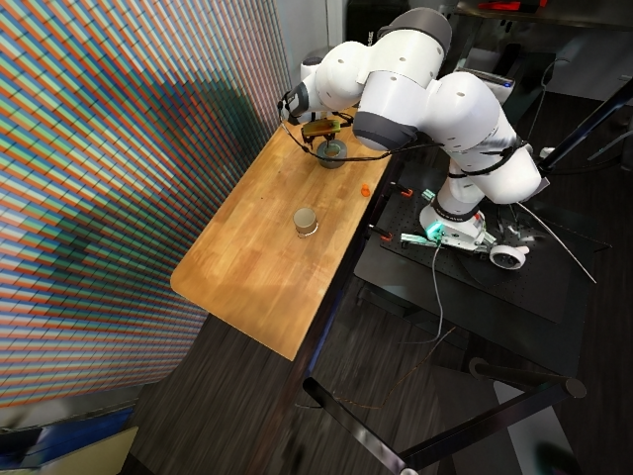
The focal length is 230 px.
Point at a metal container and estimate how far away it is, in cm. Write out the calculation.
Location: (304, 217)
Edge pixels: (301, 207), (309, 234)
Apparent size = √((309 − 301)² + (234 − 207)²) = 28 px
Real size ≈ 11.2 cm
Distance from the camera = focal length × real size ÷ apparent size = 230 × 11.2 ÷ 28 = 92.0 cm
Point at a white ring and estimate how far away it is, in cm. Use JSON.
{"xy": [502, 256], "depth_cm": 79.8}
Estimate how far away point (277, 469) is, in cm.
124.3
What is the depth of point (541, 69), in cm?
169.5
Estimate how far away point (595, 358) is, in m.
1.29
